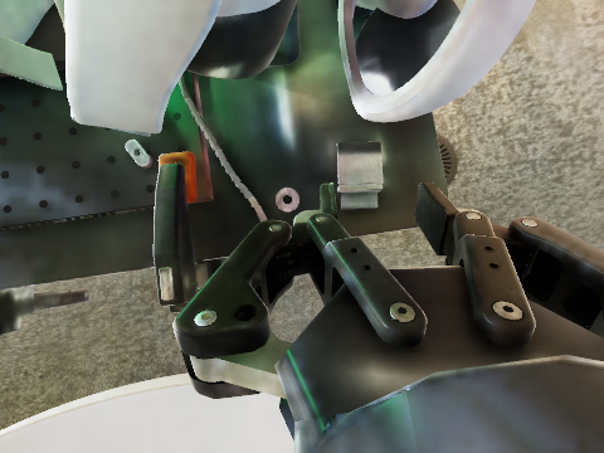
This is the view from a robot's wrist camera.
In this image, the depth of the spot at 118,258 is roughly 9.4 in.
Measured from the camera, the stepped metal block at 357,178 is 8.8 in away.
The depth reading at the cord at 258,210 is 8.4 in.
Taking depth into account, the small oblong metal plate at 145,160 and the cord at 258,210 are 3.5 in apart.
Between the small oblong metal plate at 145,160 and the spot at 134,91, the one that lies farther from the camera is the small oblong metal plate at 145,160.
